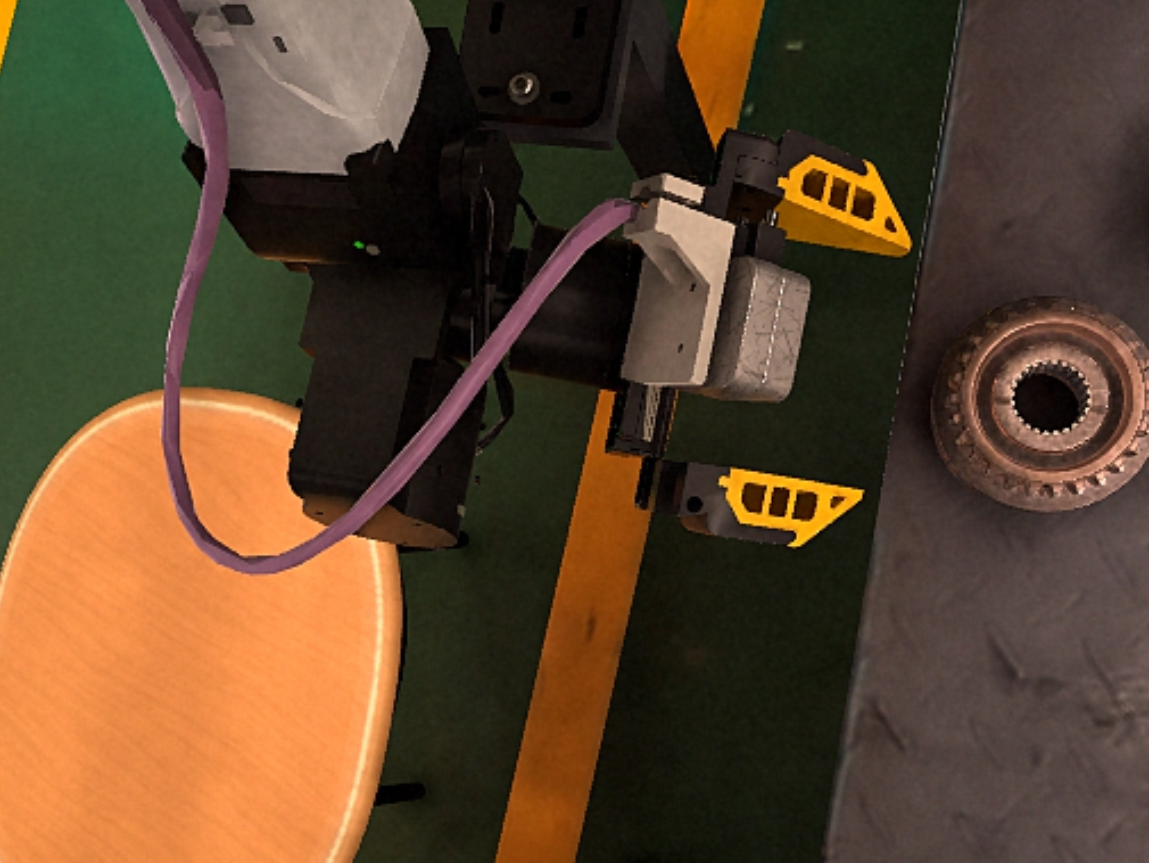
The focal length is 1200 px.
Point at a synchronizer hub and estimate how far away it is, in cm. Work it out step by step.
Pixel: (1125, 376)
Edge pixels: (1047, 296), (1047, 514)
Apparent span = 514 - 296 = 218 px
Actual span ≈ 8.4 cm
Distance = focal length · actual span / apparent span = 1200 · 8.4 / 218 = 46.2 cm
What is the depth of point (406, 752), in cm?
127.0
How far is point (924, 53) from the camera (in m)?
1.208
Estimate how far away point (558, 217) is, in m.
1.285
